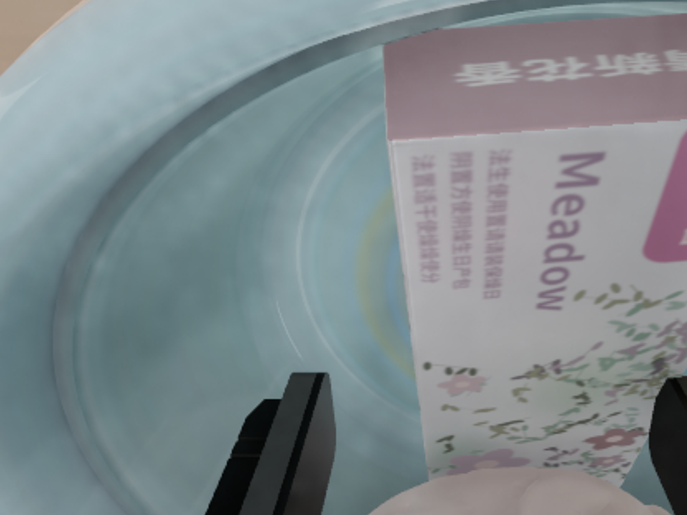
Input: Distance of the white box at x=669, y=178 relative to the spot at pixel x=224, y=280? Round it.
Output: distance from the spot at pixel x=224, y=280 to the white box at x=669, y=178 is roughly 11 cm
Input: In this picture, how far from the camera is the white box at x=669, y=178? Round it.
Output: The camera sees the white box at x=669, y=178 at a depth of 7 cm.
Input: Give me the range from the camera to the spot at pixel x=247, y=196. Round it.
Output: The distance from the camera to the spot at pixel x=247, y=196 is 15 cm.
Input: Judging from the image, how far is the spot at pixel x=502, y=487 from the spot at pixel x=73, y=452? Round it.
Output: The Euclidean distance from the spot at pixel x=502, y=487 to the spot at pixel x=73, y=452 measures 9 cm.
